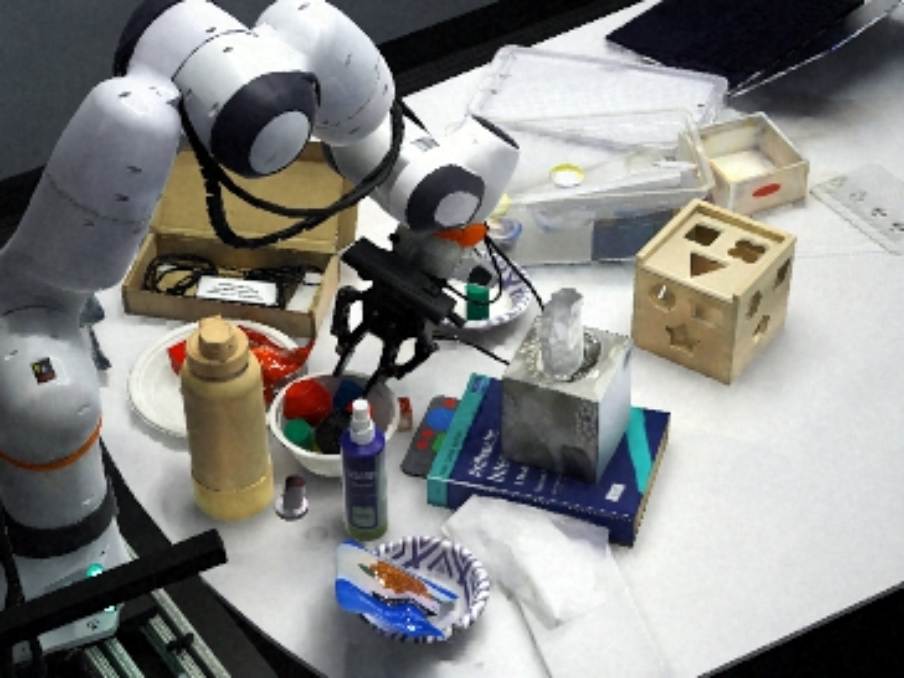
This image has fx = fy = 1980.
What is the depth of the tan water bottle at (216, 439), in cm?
223.1
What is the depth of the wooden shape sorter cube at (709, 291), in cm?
242.3
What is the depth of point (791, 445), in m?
2.318
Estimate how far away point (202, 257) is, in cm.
263.7
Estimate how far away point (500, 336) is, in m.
2.503
